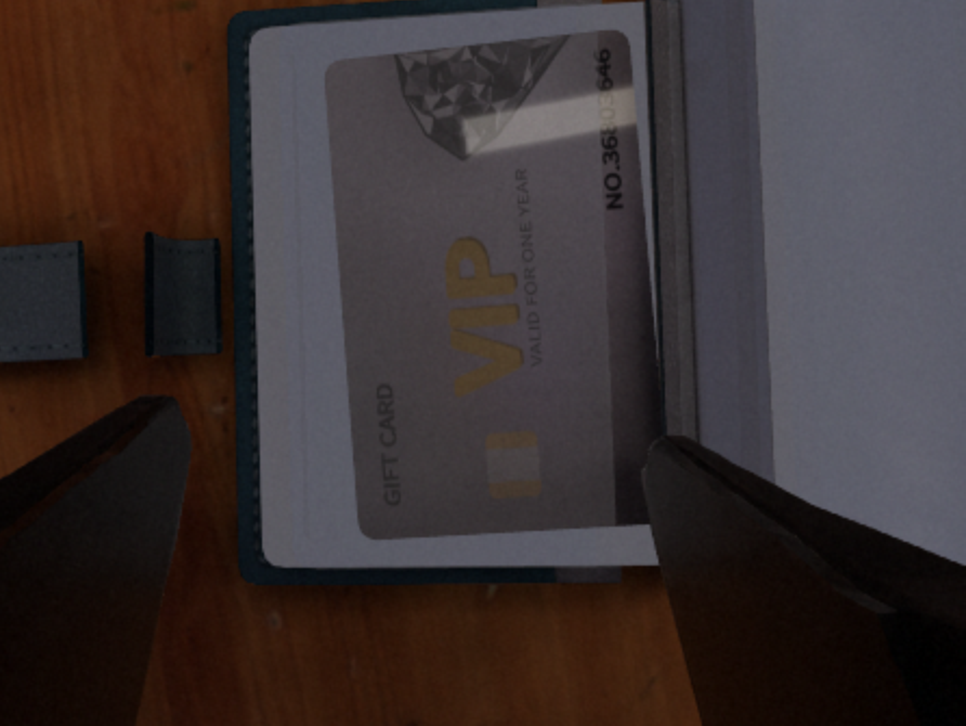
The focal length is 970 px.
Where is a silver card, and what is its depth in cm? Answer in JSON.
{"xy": [618, 180], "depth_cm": 16.7}
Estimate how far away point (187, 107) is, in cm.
18.1
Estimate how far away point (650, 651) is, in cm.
16.9
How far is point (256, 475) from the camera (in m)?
0.17
